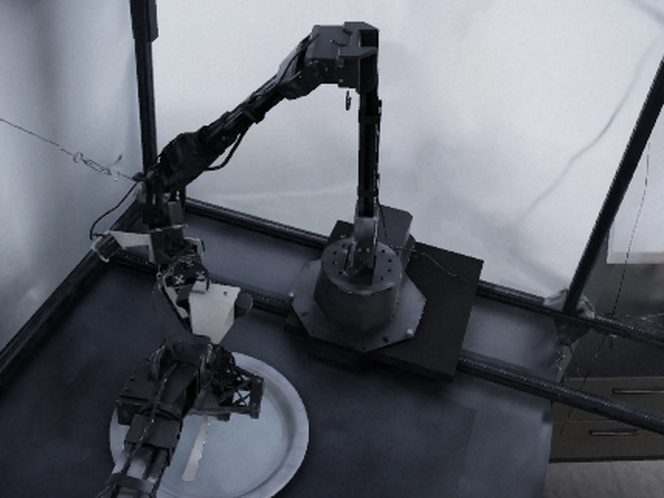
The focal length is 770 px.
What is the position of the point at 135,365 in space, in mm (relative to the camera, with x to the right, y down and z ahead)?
(-287, 170, 1109)

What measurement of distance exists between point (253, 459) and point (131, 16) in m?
0.678

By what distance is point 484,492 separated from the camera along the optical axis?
39.92 inches

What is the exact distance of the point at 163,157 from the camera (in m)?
1.041

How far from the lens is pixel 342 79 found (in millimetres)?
898

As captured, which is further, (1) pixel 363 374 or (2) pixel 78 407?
(1) pixel 363 374

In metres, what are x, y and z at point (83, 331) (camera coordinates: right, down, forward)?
(-0.377, 0.125, 1.147)

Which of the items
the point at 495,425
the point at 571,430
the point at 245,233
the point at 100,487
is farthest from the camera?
the point at 571,430

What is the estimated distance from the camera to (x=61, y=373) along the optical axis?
1.084 metres

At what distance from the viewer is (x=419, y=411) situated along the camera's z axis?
3.612 ft

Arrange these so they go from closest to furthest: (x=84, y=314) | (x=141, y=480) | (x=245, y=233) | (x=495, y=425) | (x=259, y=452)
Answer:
(x=141, y=480) < (x=259, y=452) < (x=495, y=425) < (x=84, y=314) < (x=245, y=233)

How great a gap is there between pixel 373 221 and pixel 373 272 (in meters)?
0.082

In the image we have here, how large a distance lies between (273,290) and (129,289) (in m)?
0.233

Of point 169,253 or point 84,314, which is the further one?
point 84,314

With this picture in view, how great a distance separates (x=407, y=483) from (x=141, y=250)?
0.592 meters

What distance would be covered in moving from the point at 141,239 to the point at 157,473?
1.463 feet

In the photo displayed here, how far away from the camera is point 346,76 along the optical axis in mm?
897

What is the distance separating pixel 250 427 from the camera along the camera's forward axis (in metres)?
1.049

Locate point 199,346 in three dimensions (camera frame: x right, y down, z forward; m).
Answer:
(-0.140, 0.103, 0.803)

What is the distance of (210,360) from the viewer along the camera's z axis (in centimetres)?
81.5

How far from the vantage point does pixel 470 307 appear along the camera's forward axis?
1219mm

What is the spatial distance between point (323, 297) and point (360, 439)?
0.717ft

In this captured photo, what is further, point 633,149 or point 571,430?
point 571,430
